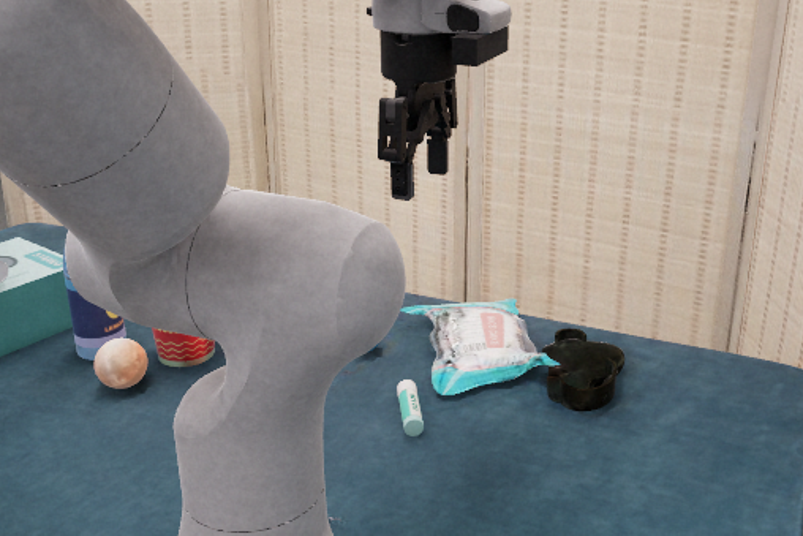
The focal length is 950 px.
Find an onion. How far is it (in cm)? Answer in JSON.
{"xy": [117, 353], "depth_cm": 117.6}
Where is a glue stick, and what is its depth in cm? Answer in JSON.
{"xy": [411, 399], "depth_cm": 115.0}
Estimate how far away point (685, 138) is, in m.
1.49
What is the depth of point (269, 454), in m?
0.69
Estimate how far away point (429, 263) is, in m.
1.80
